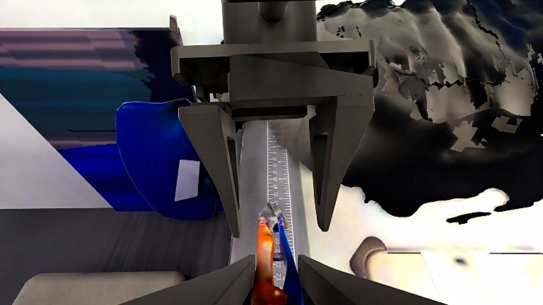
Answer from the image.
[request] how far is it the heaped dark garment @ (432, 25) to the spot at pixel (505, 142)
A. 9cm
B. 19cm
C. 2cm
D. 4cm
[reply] B.
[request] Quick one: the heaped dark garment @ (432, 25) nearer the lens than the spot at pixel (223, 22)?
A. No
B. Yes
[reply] A.
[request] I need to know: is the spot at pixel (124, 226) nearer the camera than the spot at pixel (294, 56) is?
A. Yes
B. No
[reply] B.
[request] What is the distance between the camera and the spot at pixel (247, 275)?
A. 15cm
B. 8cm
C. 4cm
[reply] B.
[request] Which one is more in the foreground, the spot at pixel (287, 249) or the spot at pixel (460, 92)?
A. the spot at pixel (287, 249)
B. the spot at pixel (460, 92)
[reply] A.
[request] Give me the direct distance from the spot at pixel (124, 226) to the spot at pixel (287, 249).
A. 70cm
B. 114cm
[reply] B.
